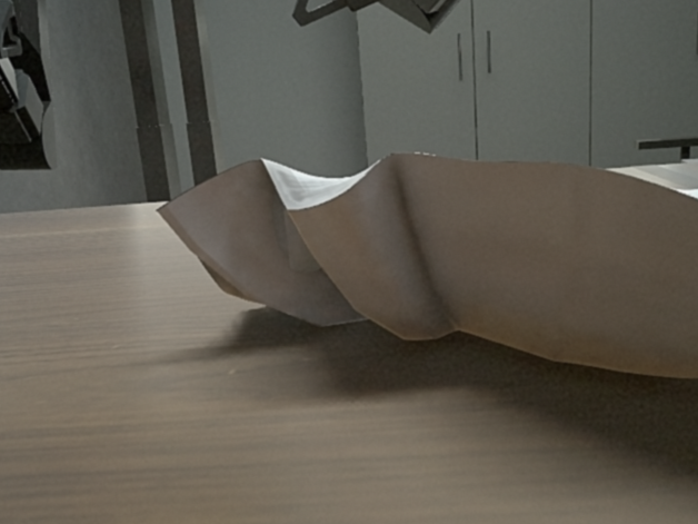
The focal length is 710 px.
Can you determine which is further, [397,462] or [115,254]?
[115,254]

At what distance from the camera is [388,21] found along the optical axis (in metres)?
2.477

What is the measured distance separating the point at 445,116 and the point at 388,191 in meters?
2.433

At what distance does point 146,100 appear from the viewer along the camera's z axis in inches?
50.59

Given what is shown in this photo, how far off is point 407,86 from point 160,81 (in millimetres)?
1360

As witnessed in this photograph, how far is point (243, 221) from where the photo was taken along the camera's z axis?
22.4cm

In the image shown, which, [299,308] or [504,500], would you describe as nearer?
[504,500]

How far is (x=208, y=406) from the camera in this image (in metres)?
0.183

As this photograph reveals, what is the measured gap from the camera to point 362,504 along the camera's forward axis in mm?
134

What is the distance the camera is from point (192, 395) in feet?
0.625

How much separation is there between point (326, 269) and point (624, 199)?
81 mm

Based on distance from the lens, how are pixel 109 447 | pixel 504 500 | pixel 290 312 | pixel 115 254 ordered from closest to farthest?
pixel 504 500
pixel 109 447
pixel 290 312
pixel 115 254

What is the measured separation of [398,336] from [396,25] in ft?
7.951

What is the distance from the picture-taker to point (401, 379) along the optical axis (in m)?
0.190

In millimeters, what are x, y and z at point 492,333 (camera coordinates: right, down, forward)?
(41, 20, 203)

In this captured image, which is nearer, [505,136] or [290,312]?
[290,312]

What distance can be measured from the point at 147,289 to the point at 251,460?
0.546 feet

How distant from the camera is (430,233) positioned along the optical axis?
0.191 m

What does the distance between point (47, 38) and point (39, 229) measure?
33.23 inches

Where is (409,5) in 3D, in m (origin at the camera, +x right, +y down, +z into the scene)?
(0.080, -0.341, 0.947)

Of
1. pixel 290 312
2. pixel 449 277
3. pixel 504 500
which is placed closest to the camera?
pixel 504 500

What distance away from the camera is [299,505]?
13.5 centimetres

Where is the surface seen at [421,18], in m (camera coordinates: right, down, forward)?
(0.097, -0.327, 0.956)
